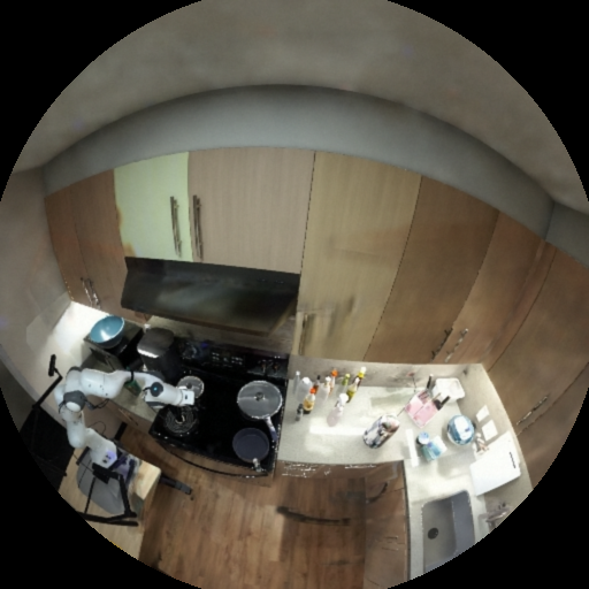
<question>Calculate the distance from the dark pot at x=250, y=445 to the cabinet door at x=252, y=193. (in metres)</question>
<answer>1.176</answer>
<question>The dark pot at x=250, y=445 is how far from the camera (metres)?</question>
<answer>0.931</answer>
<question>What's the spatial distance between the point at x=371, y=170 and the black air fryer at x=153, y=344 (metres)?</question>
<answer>1.481</answer>
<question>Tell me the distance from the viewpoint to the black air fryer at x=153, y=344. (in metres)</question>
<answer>1.161</answer>
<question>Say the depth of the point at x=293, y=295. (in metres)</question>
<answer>0.713</answer>
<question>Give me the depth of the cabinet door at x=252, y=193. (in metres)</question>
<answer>0.561</answer>
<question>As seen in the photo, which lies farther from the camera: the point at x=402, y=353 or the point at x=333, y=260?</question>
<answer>point at x=402, y=353</answer>
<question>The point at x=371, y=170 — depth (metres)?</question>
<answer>0.493</answer>
